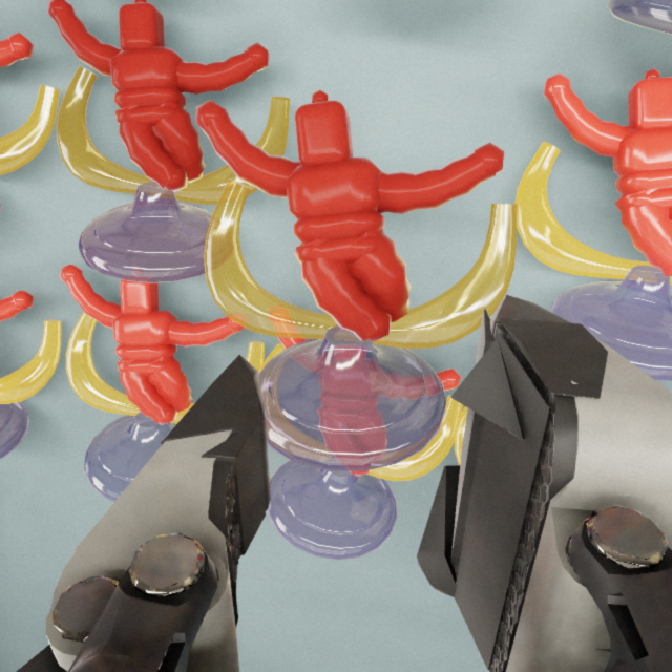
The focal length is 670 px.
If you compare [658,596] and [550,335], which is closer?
[658,596]

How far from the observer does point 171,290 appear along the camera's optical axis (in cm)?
19.5

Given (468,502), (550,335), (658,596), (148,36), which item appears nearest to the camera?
(658,596)

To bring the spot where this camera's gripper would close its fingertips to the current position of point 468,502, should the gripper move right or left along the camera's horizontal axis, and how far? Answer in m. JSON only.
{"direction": "right", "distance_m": 0.019}

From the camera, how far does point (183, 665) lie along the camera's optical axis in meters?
0.067

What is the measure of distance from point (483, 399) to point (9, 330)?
6.79 inches

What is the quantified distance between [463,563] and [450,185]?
65mm

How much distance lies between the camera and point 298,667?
250 mm

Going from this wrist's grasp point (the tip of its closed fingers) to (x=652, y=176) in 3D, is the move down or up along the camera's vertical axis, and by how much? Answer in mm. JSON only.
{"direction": "up", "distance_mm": 44}

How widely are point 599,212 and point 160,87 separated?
10.8 cm

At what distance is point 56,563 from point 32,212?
13.6cm

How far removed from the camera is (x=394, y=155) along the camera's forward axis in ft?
0.549

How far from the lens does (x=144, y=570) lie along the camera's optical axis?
7.1 cm

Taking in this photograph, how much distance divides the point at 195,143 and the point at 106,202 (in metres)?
0.045

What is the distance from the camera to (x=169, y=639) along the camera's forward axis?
0.214 ft

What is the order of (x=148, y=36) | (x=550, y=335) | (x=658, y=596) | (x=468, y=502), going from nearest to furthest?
1. (x=658, y=596)
2. (x=550, y=335)
3. (x=468, y=502)
4. (x=148, y=36)

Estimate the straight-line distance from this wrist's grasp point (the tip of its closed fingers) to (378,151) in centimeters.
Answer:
7.1

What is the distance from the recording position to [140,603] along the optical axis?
6.7 centimetres

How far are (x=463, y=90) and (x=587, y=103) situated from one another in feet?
0.093

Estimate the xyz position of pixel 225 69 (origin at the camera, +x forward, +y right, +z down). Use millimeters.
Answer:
(151, -25, -60)

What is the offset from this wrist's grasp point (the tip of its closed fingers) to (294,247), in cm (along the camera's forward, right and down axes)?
(5.5, -1.4, -3.6)

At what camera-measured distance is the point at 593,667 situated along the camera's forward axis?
75 millimetres

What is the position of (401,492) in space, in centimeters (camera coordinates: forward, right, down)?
(20.9, 2.1, 4.9)

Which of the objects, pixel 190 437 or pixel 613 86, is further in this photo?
pixel 613 86

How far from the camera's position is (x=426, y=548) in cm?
12.6

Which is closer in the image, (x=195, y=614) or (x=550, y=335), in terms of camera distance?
(x=195, y=614)

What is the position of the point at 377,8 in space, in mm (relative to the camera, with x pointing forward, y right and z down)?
(154, 10, -75)
